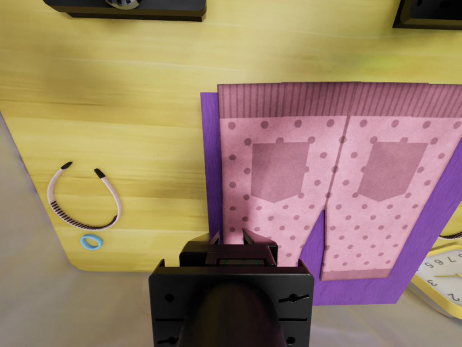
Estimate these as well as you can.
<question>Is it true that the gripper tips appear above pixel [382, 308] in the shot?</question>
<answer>yes</answer>
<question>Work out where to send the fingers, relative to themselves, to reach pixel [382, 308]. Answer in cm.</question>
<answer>32.9 right, 22.5 down, 8.6 forward</answer>
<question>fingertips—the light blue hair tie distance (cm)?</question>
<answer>37.0</answer>
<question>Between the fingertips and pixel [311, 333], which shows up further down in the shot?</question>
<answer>pixel [311, 333]</answer>
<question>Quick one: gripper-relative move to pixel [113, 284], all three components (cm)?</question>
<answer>29.0 left, 21.1 down, 12.9 forward</answer>
